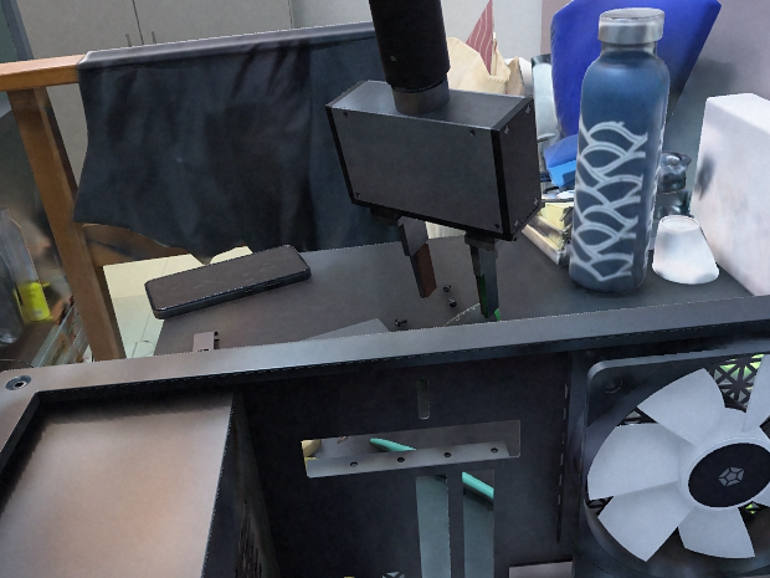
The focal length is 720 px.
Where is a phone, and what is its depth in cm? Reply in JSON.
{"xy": [232, 284], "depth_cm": 74.9}
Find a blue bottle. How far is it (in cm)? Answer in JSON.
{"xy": [624, 98], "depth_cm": 59.2}
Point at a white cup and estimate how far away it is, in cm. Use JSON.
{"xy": [682, 250], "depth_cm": 68.8}
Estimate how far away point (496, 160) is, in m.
0.446
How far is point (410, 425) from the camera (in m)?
0.297
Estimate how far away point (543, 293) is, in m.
0.701
